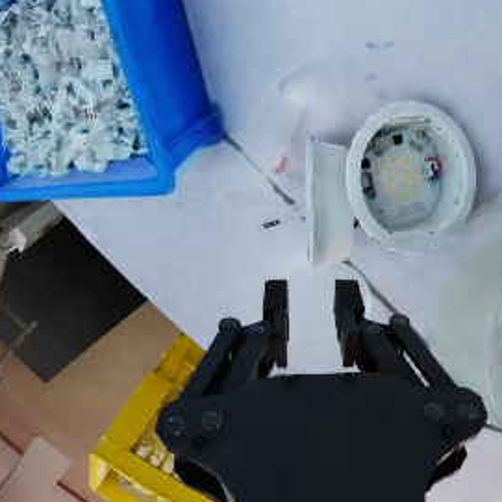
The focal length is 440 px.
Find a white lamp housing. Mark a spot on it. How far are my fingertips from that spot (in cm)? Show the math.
Where the fingertips would meet: pixel (310, 288), depth ≈ 17.4 cm
White lamp housing: pixel (378, 178), depth ≈ 21.9 cm
Forward = object depth - fingertip depth = 21.9 - 17.4 = 4.5 cm
Right of the fingertips ≈ 3.5 cm
Down from the fingertips ≈ -4.8 cm
Total distance = √(forward² + right² + down²) = √(4.5² + 3.5² + (-4.8)²) = 7.5 cm
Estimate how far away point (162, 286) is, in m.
0.373
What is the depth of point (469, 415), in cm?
10.5
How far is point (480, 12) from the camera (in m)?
0.181
